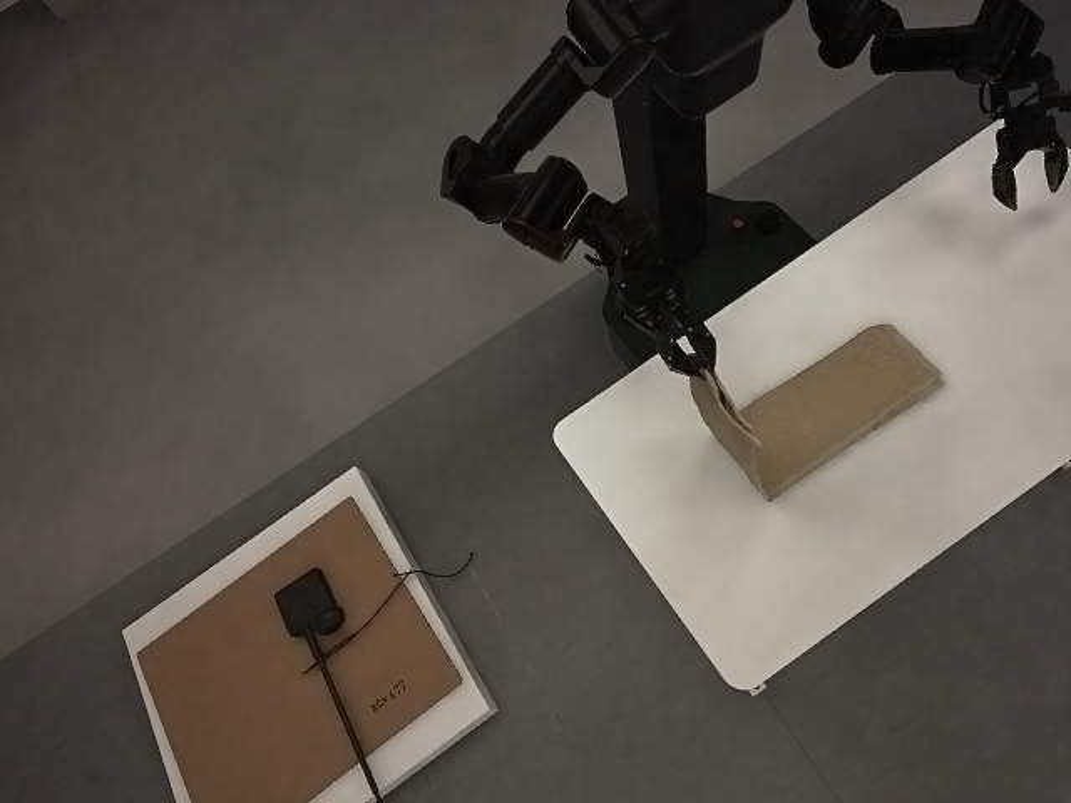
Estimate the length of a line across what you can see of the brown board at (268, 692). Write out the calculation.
Actual size: about 80.2 cm
Edge pixels: (175, 761), (408, 590)
Size in the image = sqrt((408 - 175)^2 + (761 - 590)^2) = 289 px
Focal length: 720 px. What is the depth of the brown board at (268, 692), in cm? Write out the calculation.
Distance = focal length * actual size / size in the image = 720 * 80.2 / 289 = 199.8 cm
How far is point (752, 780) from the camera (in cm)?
180.9
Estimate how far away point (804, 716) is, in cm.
184.0
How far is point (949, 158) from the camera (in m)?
1.51
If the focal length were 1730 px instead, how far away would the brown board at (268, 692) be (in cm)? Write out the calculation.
Distance = focal length * actual size / size in the image = 1730 * 80.2 / 289 = 480.1 cm
